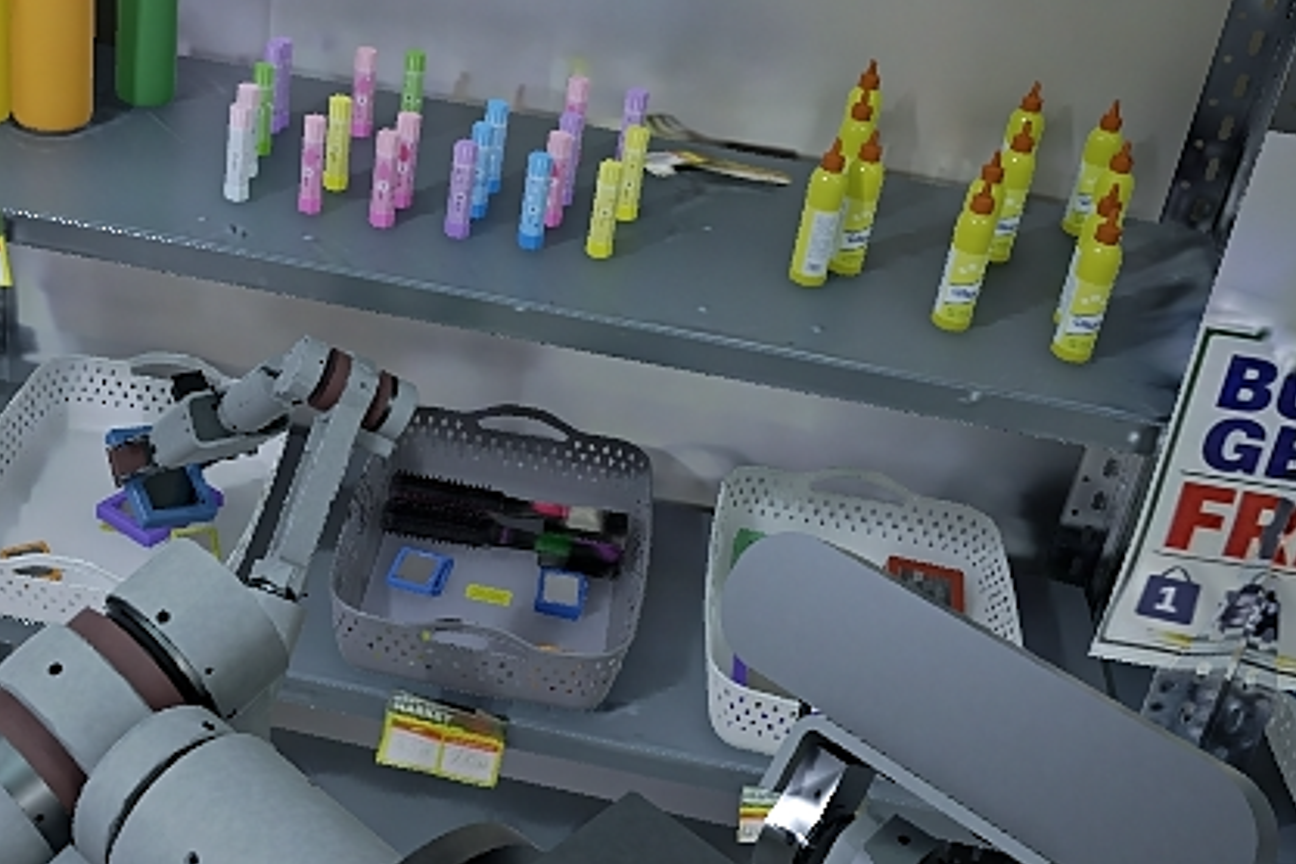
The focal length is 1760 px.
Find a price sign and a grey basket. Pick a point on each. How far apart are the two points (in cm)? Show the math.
Price sign: pixel (477, 750), depth: about 145.6 cm
Grey basket: pixel (477, 607), depth: about 157.0 cm
Gap across the image: about 9.8 cm
Depth gap = 157.0 - 145.6 = 11.4 cm
Straight-line distance = sqrt(gap across the image^2 + depth gap^2) = sqrt(9.8^2 + 11.4^2) = 15.0 cm
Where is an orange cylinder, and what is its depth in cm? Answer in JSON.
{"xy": [35, 13], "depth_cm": 139.7}
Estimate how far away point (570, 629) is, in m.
1.556
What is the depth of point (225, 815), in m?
0.710
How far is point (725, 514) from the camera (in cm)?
167.4
